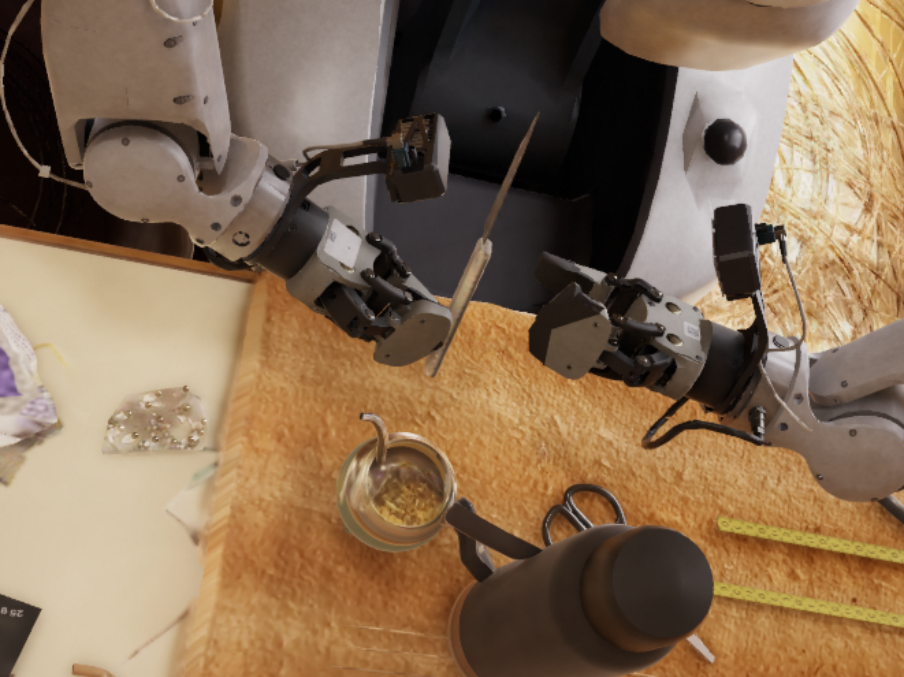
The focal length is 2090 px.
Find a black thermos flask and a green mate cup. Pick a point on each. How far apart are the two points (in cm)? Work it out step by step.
Black thermos flask: at (501, 636), depth ≈ 141.1 cm
Green mate cup: at (421, 482), depth ≈ 147.4 cm
Difference across the image ≈ 11.2 cm
Depth difference = 147.4 − 141.1 = 6.3 cm
Total distance = √(difference across the image² + depth difference²) = √(11.2² + 6.3²) = 12.9 cm
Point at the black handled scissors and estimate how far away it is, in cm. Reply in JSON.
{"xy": [579, 524], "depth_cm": 156.8}
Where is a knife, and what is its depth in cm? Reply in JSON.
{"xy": [457, 307], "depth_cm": 146.0}
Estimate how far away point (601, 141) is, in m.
2.23
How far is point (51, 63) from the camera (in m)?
1.30
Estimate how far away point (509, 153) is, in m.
2.21
